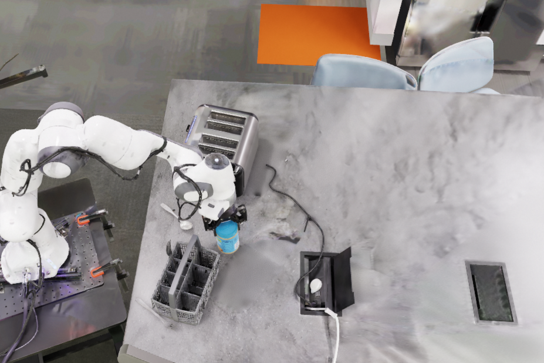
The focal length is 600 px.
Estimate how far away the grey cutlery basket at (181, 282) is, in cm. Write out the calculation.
Actual span: about 25.4 cm
Edges: (171, 319), (200, 245)
Span in pixels = sqrt((200 - 171)^2 + (319 - 245)^2) = 79 px
Distance = focal length * actual span / span in pixels = 600 * 25.4 / 79 = 192.9 cm
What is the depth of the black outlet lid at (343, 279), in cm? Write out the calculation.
Actual span: about 19.5 cm
Edges: (342, 251), (345, 307)
Span in pixels = sqrt((345 - 342)^2 + (307 - 251)^2) = 56 px
Distance = focal length * actual span / span in pixels = 600 * 19.5 / 56 = 208.9 cm
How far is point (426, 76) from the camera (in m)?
2.750
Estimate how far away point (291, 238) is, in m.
2.126
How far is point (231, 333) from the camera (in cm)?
192.3
